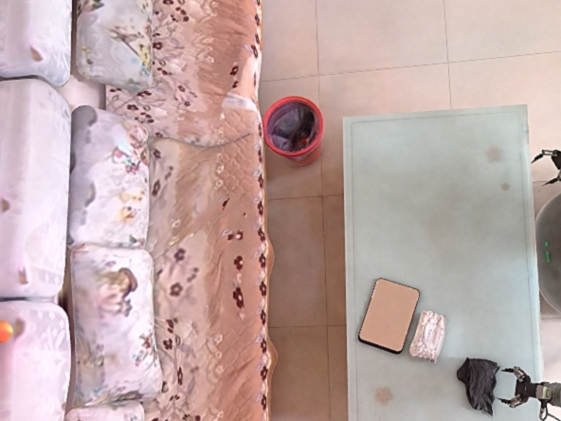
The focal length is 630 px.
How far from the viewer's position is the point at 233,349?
2436mm

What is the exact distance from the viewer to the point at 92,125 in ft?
8.175

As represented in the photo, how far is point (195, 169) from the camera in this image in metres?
2.624

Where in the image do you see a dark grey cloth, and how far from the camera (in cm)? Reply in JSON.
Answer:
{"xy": [473, 375], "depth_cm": 221.7}

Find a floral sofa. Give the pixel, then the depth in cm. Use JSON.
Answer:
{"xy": [216, 271], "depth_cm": 253.1}

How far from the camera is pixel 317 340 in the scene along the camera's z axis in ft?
9.183

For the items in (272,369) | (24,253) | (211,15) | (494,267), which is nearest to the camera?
(24,253)

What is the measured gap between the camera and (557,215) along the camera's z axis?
98.50 inches

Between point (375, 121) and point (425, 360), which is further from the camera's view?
point (375, 121)

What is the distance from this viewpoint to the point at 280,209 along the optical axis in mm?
2969

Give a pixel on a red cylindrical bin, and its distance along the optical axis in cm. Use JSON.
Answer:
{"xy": [292, 116], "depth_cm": 278.1}

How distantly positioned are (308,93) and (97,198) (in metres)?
1.176

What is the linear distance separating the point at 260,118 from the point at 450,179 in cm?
84.0

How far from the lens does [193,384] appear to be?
2430mm

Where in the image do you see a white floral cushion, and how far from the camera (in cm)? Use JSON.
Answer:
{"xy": [97, 271], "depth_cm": 236.3}

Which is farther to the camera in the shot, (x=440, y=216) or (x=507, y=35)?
(x=507, y=35)

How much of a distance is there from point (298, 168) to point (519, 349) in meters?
1.299

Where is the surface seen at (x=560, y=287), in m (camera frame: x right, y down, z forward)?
(1.098, 0.304, 2.445)

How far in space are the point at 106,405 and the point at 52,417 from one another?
8.68 inches

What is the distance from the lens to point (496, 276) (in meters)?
2.308

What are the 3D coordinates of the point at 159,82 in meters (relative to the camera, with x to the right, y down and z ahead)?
(-0.532, -0.557, 2.819)
